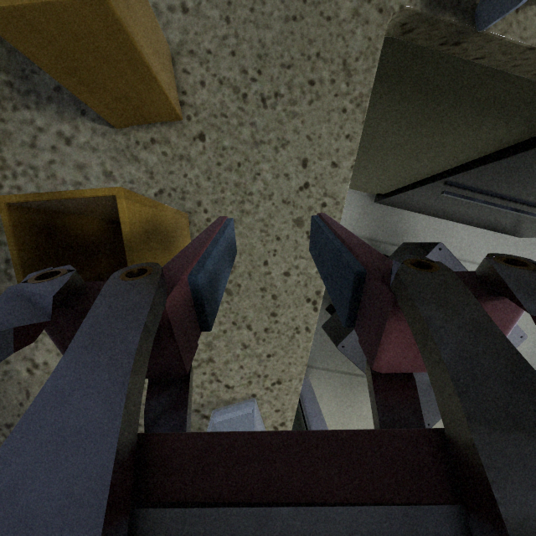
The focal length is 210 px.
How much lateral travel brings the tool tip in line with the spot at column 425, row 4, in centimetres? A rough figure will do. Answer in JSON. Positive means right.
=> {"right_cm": 20}
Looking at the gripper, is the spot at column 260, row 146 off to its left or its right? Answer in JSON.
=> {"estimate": "left"}
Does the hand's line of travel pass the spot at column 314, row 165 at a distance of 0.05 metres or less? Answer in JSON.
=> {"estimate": false}
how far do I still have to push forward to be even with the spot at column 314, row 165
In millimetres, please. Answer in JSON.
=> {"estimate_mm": 211}
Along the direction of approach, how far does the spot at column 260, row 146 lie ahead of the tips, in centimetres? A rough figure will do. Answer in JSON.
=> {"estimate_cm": 22}
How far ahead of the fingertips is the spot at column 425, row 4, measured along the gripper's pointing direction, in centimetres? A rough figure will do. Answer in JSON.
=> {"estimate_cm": 29}
